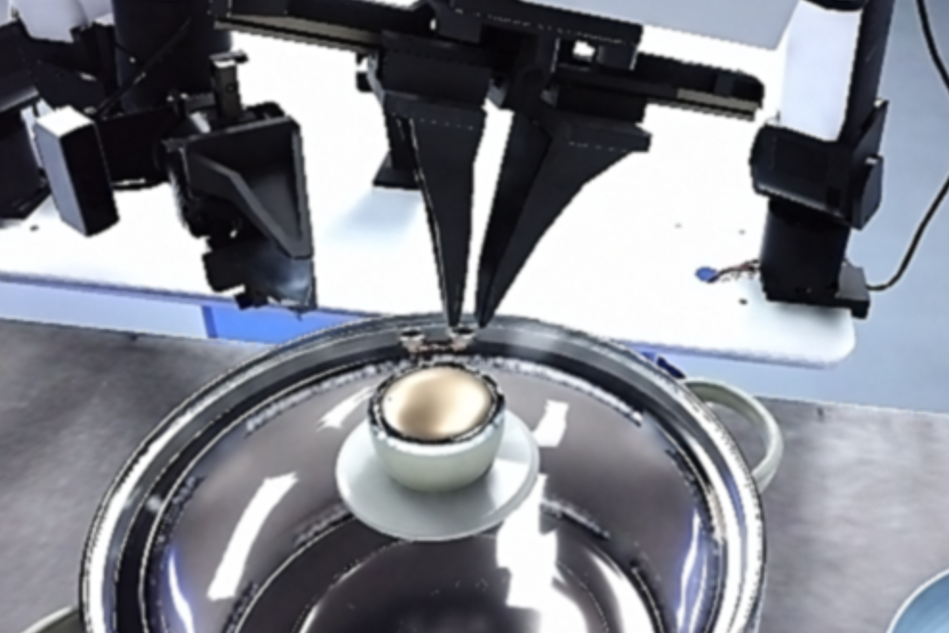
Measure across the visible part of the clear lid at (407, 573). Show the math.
Real size: about 22.5 cm
Edge pixels: (78, 573), (763, 573)
Size in the image = 763 - 78 = 685 px
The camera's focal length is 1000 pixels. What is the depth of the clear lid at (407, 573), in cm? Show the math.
Distance = focal length * real size / size in the image = 1000 * 22.5 / 685 = 32.8 cm
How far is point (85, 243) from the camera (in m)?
0.716
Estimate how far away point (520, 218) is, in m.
0.308
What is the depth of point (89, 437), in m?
0.569
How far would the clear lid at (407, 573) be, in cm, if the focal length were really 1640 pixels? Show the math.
Distance = focal length * real size / size in the image = 1640 * 22.5 / 685 = 53.9 cm
